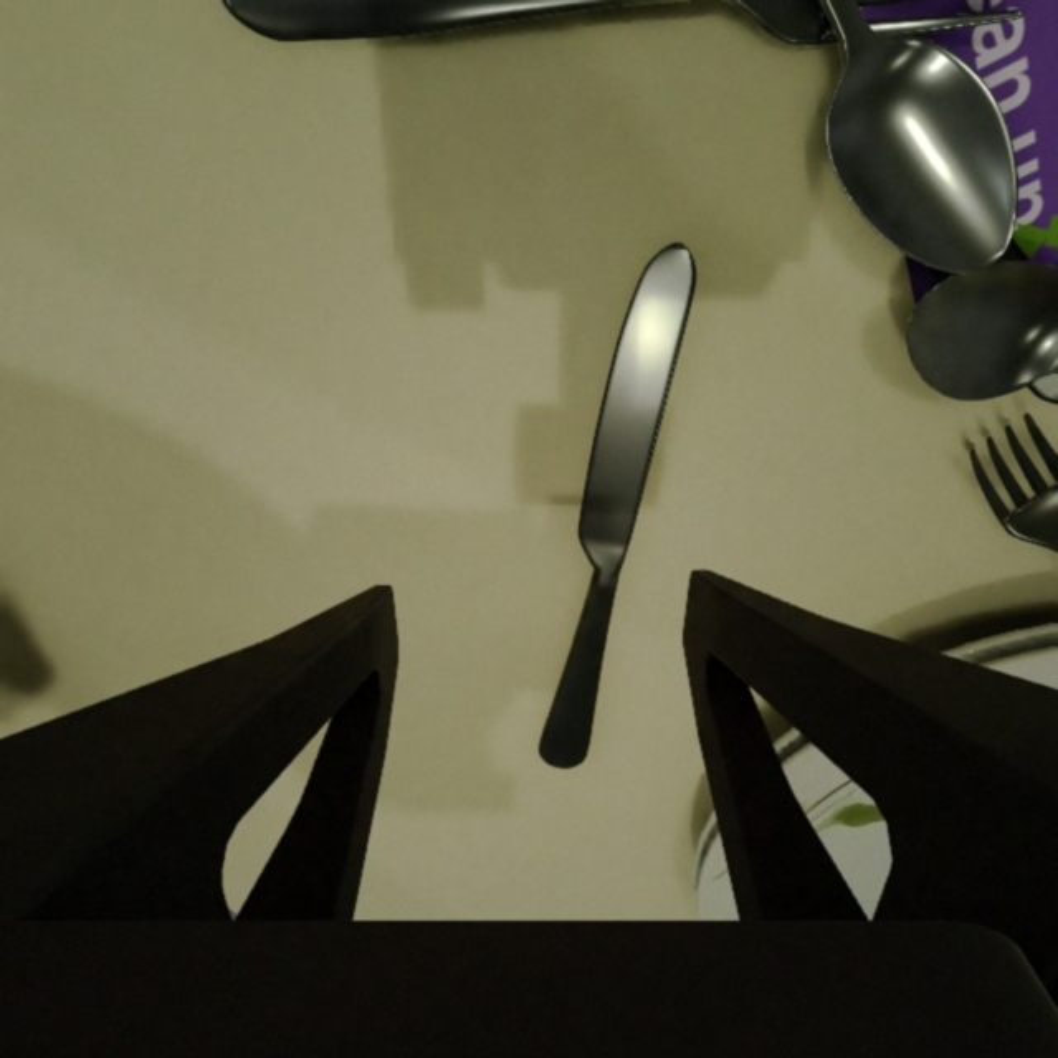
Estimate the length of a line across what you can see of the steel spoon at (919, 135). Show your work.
Real size ~ 4.3 cm
Edges: (826, 139), (1009, 132)
Size in the image = sqrt((1009 - 826)**2 + (139 - 132)**2) = 183 px
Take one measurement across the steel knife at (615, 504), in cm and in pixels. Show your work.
Real size ~ 1.9 cm
Edges: (583, 497), (639, 510)
Size in the image = sqrt((639 - 583)**2 + (510 - 497)**2) = 57 px
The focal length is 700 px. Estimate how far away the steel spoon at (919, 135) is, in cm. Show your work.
Distance = focal length * real size / size in the image = 700 * 4.3 / 183 = 16.4 cm
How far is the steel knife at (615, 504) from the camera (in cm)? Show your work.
Distance = focal length * real size / size in the image = 700 * 1.9 / 57 = 23.3 cm
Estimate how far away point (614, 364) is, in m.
0.212
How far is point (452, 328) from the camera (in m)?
0.207
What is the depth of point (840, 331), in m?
0.208
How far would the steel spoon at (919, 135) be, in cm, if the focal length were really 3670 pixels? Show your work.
Distance = focal length * real size / size in the image = 3670 * 4.3 / 183 = 86.2 cm
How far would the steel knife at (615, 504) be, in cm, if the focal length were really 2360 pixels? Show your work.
Distance = focal length * real size / size in the image = 2360 * 1.9 / 57 = 78.7 cm
